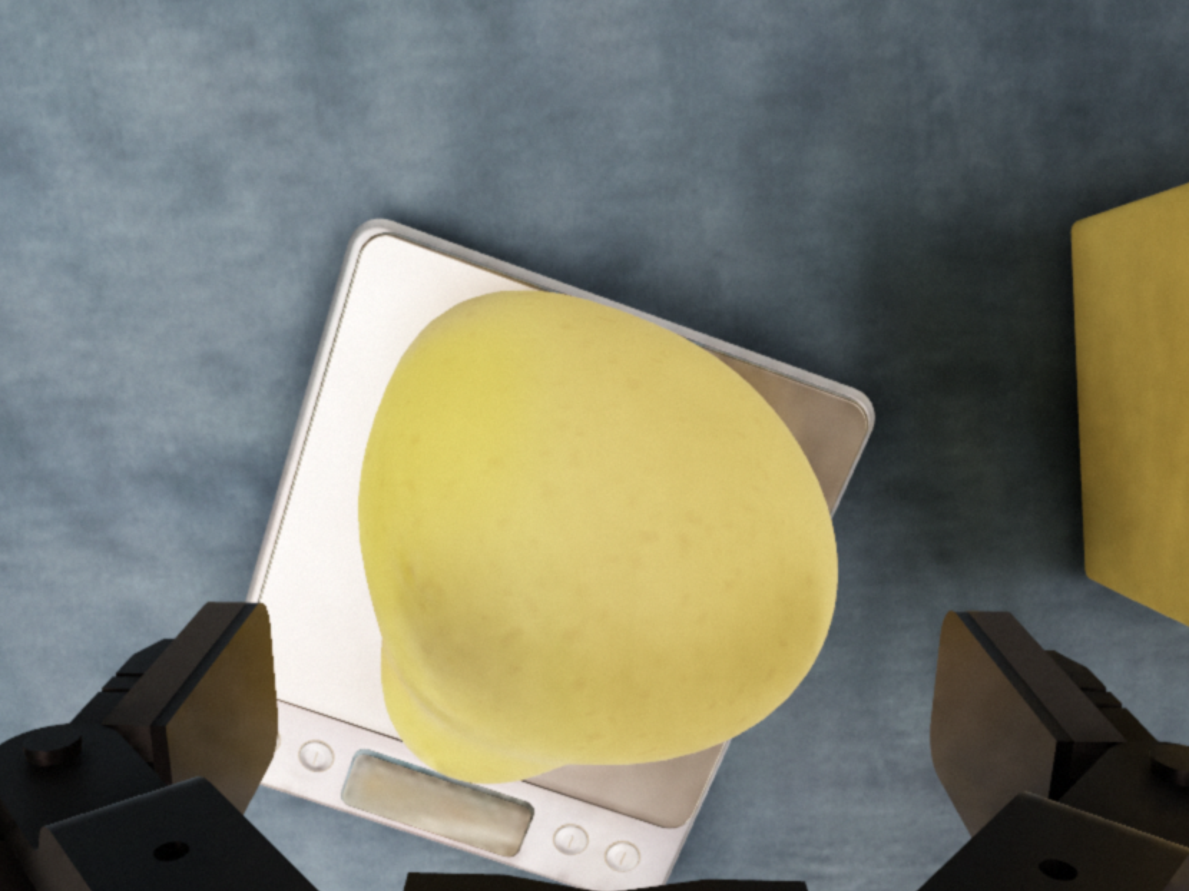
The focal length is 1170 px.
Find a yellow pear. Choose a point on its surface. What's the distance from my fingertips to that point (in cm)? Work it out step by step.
Where the fingertips would meet: pixel (600, 657), depth ≈ 15.6 cm
Yellow pear: pixel (523, 628), depth ≈ 15.3 cm
Forward = object depth - fingertip depth = 15.3 - 15.6 = -0.3 cm
Right of the fingertips ≈ -1.0 cm
Down from the fingertips ≈ -0.4 cm
Distance = √(forward² + right² + down²) = √((-0.3)² + (-1.0)² + (-0.4)²) = 1.1 cm
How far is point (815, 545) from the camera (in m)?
0.173
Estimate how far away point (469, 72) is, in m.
0.218
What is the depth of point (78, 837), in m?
0.084
